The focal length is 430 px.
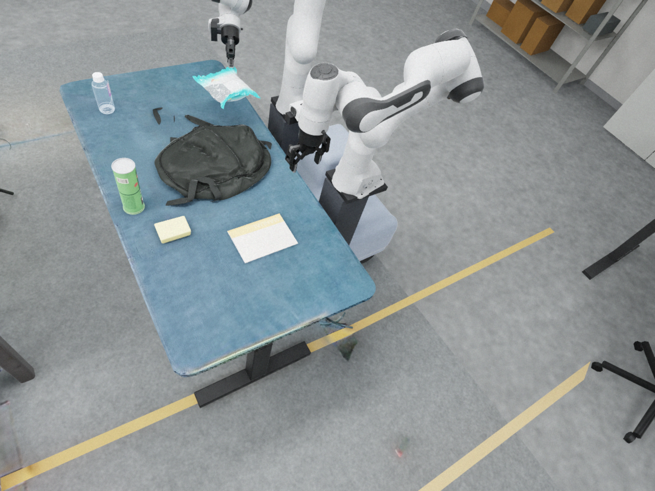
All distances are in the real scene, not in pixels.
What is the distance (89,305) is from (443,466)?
5.966 ft

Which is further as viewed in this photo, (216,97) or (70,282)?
(70,282)

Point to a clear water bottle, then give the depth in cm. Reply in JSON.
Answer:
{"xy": [106, 103], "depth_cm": 170.7}

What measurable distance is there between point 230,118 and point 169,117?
0.252m

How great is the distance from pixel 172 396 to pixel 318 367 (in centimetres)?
67.2

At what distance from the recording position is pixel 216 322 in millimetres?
1331

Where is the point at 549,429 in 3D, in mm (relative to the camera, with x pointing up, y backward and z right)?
(-916, -2143, 1104)

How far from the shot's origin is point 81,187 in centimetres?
245.0

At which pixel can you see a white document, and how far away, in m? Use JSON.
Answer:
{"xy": [261, 238], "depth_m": 1.540}

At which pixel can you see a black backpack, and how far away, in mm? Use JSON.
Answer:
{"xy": [214, 171], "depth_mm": 1641}

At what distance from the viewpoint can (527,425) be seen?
2.135m

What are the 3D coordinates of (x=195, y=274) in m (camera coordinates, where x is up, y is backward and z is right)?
(-0.095, -1.413, -0.432)

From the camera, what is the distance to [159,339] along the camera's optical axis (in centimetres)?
203.8

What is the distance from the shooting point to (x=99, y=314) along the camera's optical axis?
2.053 metres

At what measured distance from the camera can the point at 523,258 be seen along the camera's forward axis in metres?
2.777

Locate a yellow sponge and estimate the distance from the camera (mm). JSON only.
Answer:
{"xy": [180, 226], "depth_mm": 1478}

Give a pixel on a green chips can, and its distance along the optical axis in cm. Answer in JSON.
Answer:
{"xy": [127, 183], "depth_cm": 138.1}

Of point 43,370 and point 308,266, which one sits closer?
point 308,266

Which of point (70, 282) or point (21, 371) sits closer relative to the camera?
point (21, 371)

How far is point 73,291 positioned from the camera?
2.095 metres

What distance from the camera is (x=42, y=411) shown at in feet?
5.834

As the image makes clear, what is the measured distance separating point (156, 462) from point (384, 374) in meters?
1.081
